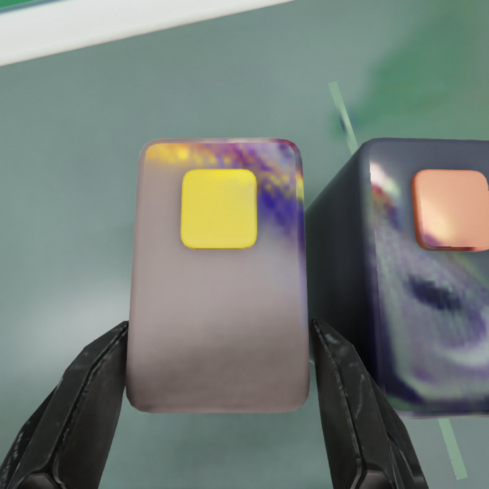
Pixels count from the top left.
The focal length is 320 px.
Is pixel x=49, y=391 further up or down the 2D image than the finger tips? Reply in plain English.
In the 2D image, pixel x=49, y=391 appears further down.
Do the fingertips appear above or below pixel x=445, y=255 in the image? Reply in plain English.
The fingertips appear below pixel x=445, y=255 in the image.
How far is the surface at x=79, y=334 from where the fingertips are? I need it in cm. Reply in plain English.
Around 11.3 centimetres to the surface at x=79, y=334.
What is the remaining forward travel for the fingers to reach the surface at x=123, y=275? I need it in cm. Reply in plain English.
About 6.7 centimetres, forward only.
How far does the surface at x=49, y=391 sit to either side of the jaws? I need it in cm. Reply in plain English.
10.2 centimetres to the left.
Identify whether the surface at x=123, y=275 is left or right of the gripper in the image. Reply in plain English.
Confirmed: left.
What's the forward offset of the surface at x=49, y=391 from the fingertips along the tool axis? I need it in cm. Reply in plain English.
The surface at x=49, y=391: 2.1 centimetres.
